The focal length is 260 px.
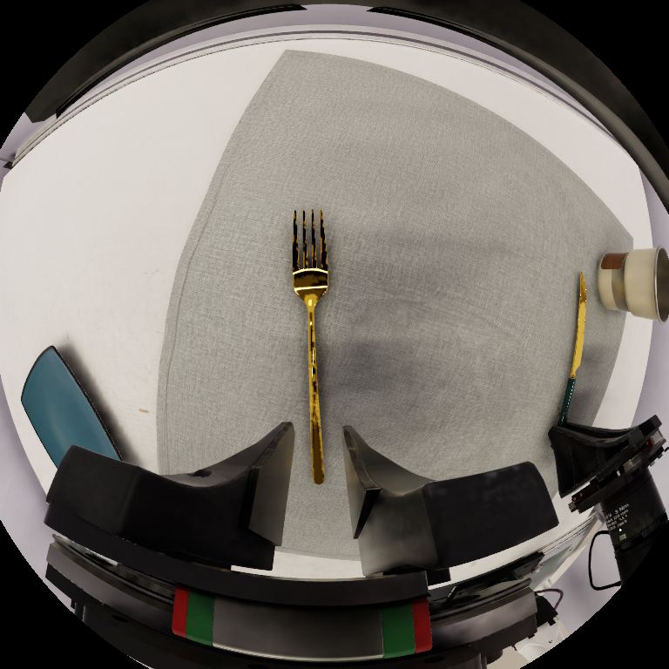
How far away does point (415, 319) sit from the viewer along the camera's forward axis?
7.22 inches

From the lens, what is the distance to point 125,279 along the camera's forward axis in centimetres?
16.9

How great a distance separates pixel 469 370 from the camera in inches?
7.56

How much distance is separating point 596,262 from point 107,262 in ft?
1.62

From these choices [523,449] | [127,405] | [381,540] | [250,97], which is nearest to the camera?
[381,540]

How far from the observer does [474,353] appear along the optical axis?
0.19 m

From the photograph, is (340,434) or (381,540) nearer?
(381,540)

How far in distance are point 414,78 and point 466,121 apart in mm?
61

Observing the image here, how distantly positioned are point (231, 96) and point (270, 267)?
16.5 cm

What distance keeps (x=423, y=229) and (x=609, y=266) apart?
22.5 cm

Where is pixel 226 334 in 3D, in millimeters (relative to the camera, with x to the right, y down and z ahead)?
(-78, 0, 180)

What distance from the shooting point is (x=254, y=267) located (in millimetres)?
173

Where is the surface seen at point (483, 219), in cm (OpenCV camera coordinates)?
(11.9, -9.1, 17.3)

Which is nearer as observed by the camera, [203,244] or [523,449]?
[203,244]

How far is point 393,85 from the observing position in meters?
0.15

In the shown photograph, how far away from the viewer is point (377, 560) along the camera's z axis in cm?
5.4

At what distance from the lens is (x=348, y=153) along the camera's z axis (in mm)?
161
